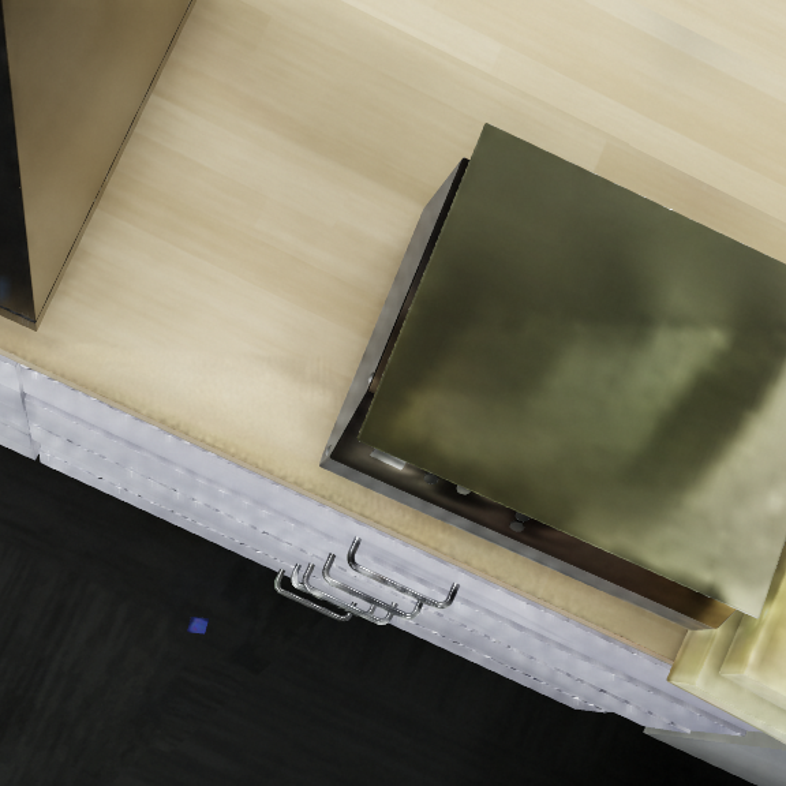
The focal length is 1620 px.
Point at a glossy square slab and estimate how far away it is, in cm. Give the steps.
Location: (583, 288)
Endpoints: (552, 526), (689, 218)
Span in the image = √((689 - 552)² + (526 - 218)²) = 337 px
Real span ≈ 27.0 cm
Distance from the camera = focal length · real span / span in the image = 1620 · 27.0 / 337 = 129.8 cm
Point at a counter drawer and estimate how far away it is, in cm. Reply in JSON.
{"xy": [169, 516], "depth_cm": 200.7}
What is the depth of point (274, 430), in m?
1.368
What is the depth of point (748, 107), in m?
1.495
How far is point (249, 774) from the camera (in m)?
2.146
